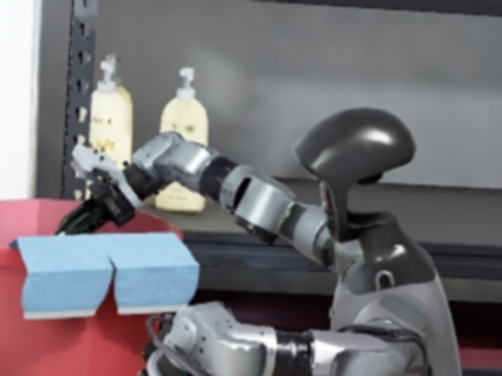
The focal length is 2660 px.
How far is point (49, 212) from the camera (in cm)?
361.3
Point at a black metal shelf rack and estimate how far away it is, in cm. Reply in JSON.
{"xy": [491, 234], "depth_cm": 384.9}
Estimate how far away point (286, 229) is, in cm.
335.0
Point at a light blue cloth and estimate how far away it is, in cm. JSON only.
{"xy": [145, 269], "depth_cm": 333.7}
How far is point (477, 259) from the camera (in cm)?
378.3
